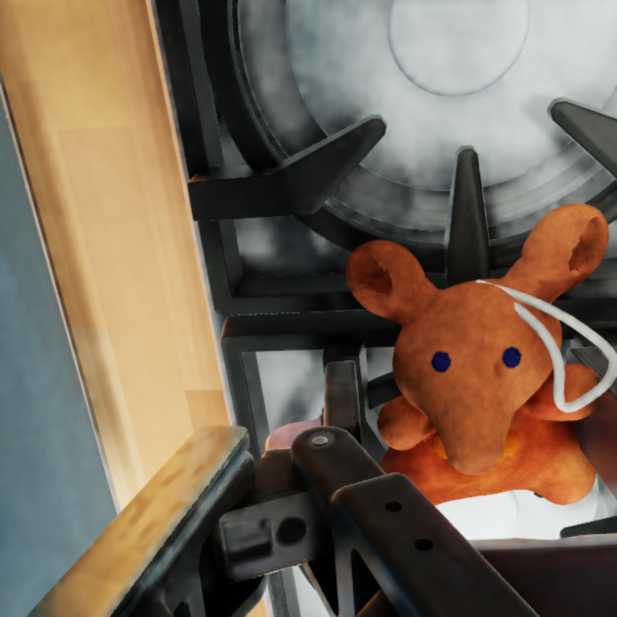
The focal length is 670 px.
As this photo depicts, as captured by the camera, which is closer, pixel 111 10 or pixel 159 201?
pixel 111 10

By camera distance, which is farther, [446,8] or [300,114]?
[300,114]

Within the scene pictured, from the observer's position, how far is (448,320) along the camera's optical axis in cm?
13.7

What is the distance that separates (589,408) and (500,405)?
0.02 metres

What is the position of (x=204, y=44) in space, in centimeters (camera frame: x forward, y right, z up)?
(15.2, -2.3, 6.0)

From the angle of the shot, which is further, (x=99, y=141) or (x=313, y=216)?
(x=99, y=141)

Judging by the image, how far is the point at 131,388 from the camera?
0.23 metres

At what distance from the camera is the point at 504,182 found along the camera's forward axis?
0.17 metres

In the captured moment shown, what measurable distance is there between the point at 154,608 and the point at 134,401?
0.16 meters

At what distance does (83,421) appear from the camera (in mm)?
175

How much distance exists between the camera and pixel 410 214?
0.18 m

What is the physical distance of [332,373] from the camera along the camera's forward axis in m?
0.15

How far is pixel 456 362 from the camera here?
0.441 feet

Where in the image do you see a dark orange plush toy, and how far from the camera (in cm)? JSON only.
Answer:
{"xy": [462, 397], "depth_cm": 13.2}

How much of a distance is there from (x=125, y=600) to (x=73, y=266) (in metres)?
0.15

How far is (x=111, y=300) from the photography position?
21.9 centimetres

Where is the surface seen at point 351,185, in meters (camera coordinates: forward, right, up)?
(0.176, 0.011, 0.032)

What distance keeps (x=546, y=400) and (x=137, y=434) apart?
151mm
